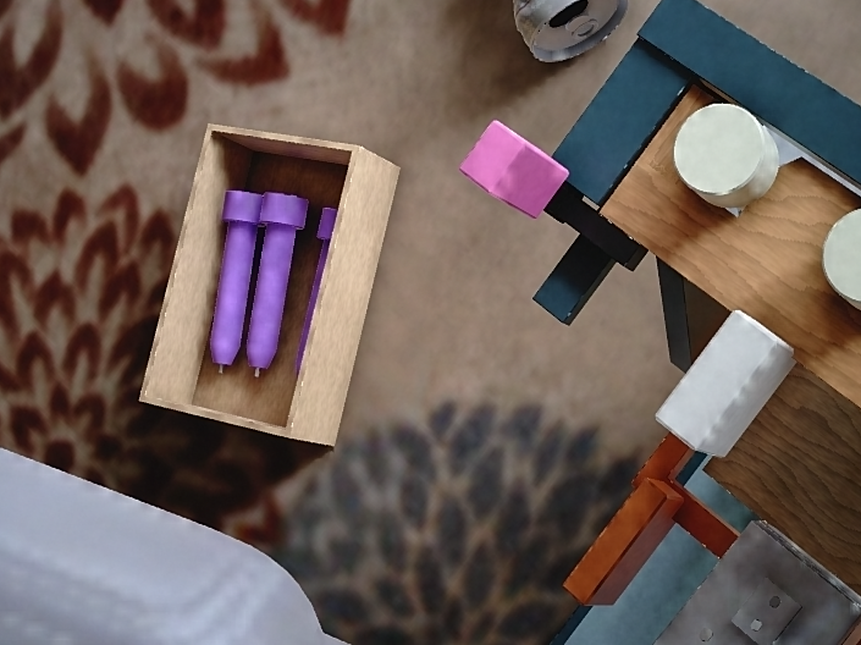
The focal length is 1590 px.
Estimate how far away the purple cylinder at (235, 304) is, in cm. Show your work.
Physical span ≈ 9.2 cm
Endpoints: (230, 365), (246, 192)
Span in the image = √((246 - 230)² + (365 - 192)²) = 174 px
Distance from the camera = focal length · physical span / span in the image = 1590 · 9.2 / 174 = 84.1 cm
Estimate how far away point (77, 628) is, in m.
0.34
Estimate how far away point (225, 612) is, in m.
0.36
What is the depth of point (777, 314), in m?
0.41
